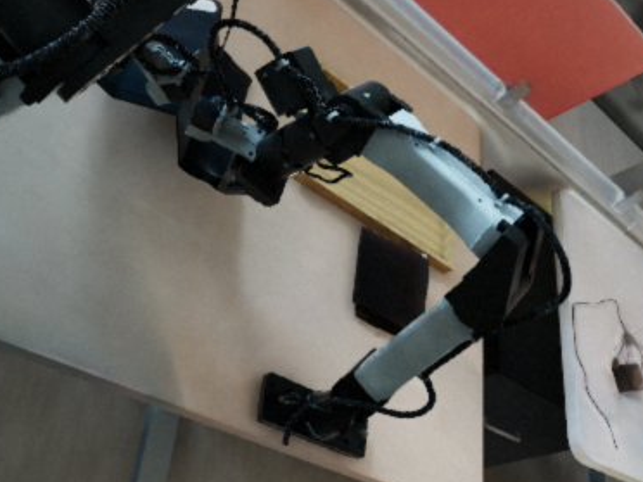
| farther of the surface at (524,128) and the wooden tray wall seen at (396,237) | The surface at (524,128). |
| depth to the folded black towel seen at (401,292) | 137 centimeters. |
| estimated depth of the surface at (623,311) | 201 centimeters. |
| camera depth of the surface at (35,406) | 167 centimeters. |
| camera-to-surface at (322,54) distance | 149 centimeters. |
